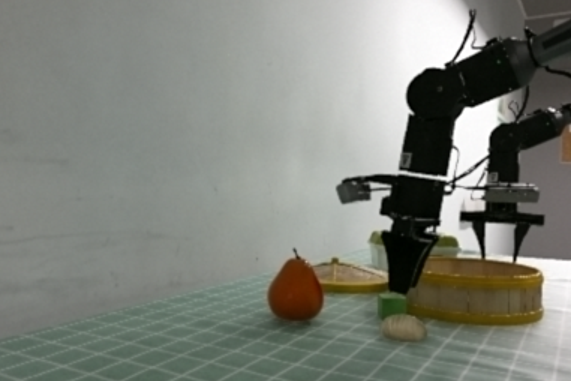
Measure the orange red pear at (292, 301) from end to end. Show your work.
Real size ≈ 7.9 cm
Opposite edges: (281, 319), (313, 271)
Size in the image = sqrt((313 - 281)^2 + (319 - 271)^2) = 58 px
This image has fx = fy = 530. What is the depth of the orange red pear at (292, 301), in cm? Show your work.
Depth = focal length * real size / size in the image = 530 * 7.9 / 58 = 72.2 cm
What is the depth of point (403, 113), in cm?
198.6
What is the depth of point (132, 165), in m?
0.820
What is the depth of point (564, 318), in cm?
77.7
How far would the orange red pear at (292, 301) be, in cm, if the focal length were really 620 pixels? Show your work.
Depth = focal length * real size / size in the image = 620 * 7.9 / 58 = 84.4 cm
